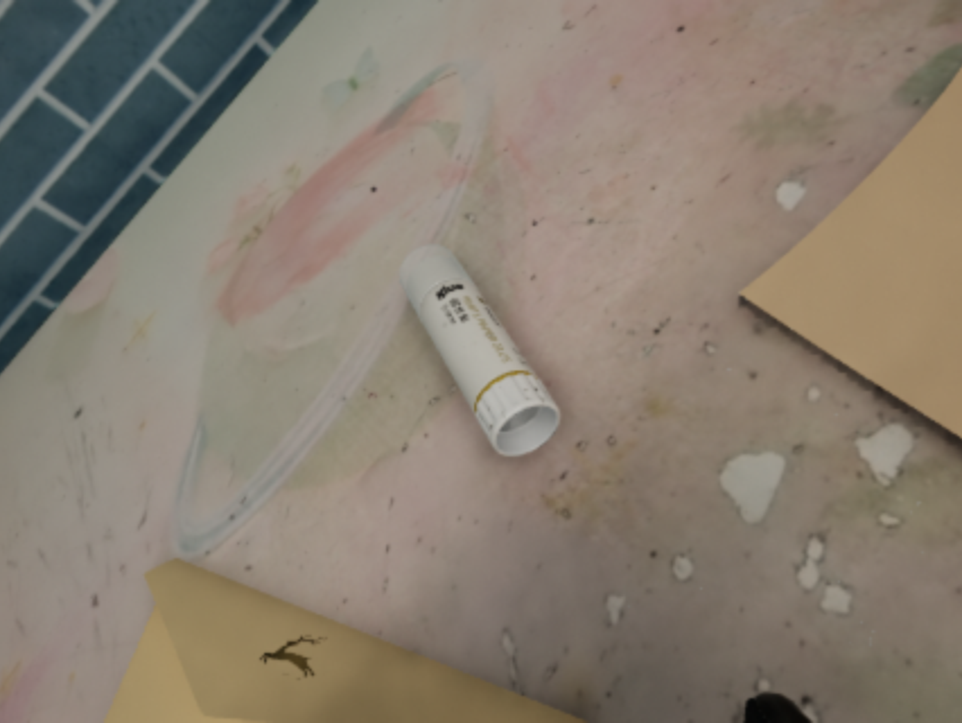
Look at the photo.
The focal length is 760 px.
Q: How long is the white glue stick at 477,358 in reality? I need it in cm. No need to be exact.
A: 7
